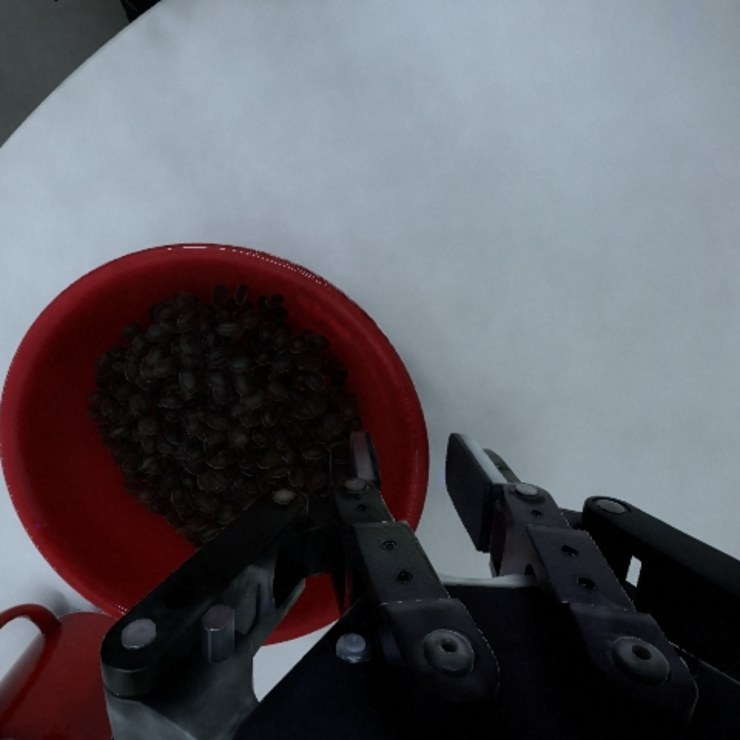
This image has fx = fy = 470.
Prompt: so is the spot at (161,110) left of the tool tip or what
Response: Yes.

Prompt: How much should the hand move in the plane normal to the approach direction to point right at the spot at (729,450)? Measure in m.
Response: 0.172 m to the right, then 0.026 m down.

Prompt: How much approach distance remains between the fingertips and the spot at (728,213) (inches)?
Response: Roughly 2.7 in.

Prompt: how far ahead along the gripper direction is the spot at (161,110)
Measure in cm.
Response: Roughly 7.3 cm.

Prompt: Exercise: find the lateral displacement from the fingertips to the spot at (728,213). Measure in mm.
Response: 147 mm to the right.

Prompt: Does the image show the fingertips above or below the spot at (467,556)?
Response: Above.

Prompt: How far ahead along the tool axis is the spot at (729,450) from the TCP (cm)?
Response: Roughly 6.7 cm.

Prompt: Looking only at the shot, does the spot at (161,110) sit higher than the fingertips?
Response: Yes.

